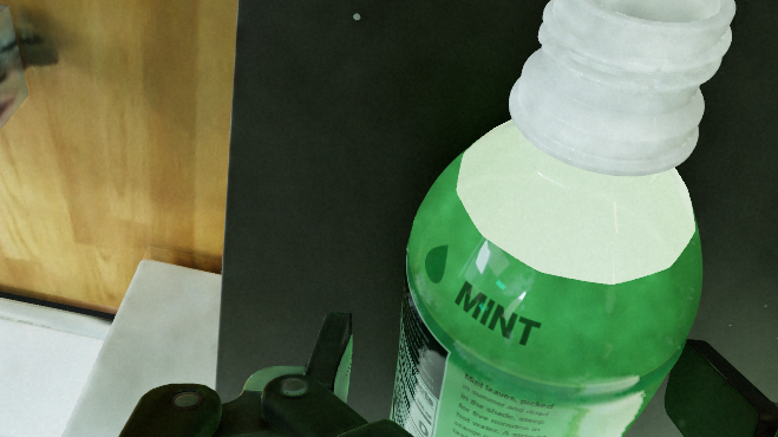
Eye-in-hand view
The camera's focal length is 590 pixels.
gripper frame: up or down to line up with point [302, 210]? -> up
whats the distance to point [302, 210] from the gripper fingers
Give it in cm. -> around 6.9 centimeters
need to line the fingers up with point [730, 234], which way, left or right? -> right
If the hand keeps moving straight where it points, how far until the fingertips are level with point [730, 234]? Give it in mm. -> around 10 millimeters
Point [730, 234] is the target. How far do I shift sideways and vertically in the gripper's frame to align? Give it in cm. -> 6.6 centimeters right, 2.8 centimeters up
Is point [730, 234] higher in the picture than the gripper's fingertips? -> yes
